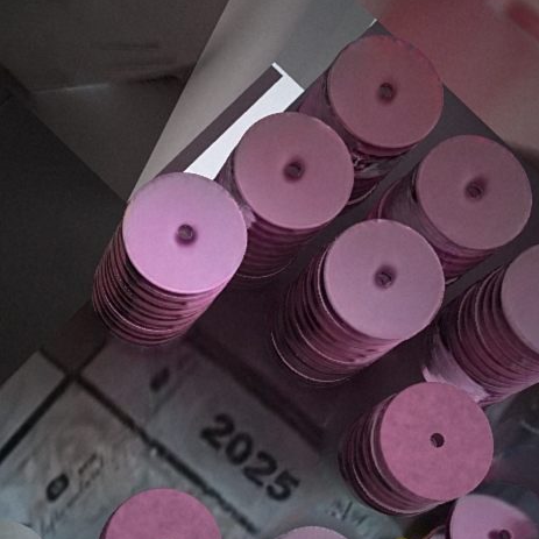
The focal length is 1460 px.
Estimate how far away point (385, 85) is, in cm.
106.9
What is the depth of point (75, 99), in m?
1.70
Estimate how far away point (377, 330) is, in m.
1.01
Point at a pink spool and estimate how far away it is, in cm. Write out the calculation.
Location: (357, 278)
Edge pixels: (337, 238), (426, 326)
Span in pixels = sqrt((426 - 337)**2 + (326 - 238)**2) = 125 px
True span ~ 8.7 cm
Depth = focal length * true span / span in pixels = 1460 * 8.7 / 125 = 101.6 cm
